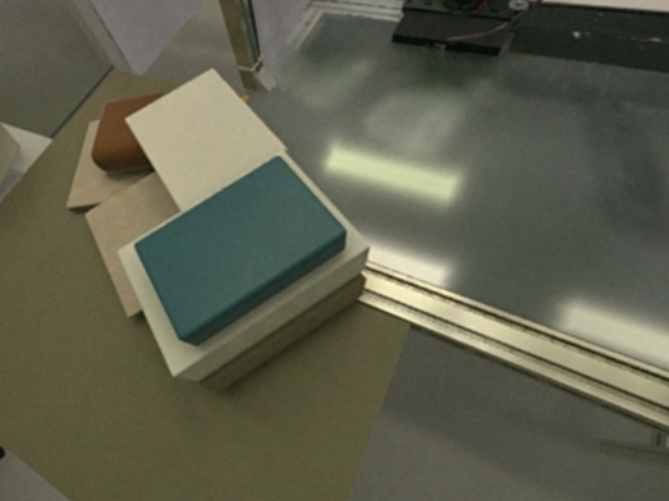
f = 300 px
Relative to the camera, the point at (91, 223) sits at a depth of 41 cm.
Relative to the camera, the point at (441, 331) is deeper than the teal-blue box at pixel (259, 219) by 10 cm.
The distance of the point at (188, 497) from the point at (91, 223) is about 41 cm.
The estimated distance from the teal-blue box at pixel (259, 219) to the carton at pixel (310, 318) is 12 cm.
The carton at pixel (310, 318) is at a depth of 32 cm.
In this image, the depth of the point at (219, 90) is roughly 42 cm.
